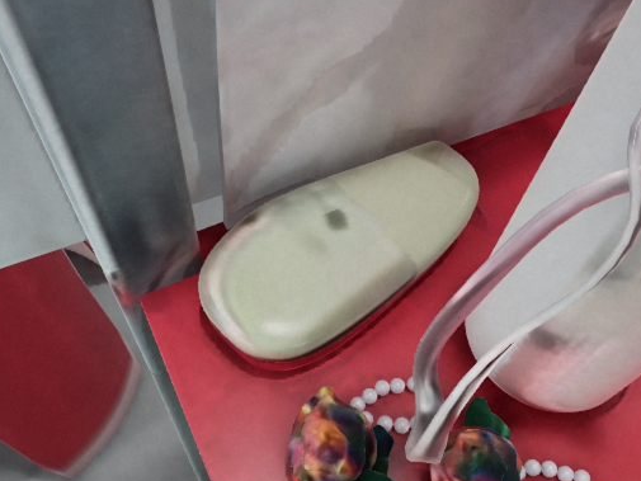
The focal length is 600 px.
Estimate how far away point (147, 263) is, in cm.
27.1
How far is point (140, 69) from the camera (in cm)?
18.8
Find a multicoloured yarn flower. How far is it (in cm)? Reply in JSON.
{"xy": [338, 451], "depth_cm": 23.3}
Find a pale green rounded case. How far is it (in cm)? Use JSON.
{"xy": [345, 264], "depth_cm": 27.7}
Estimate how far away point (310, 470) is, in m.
0.232
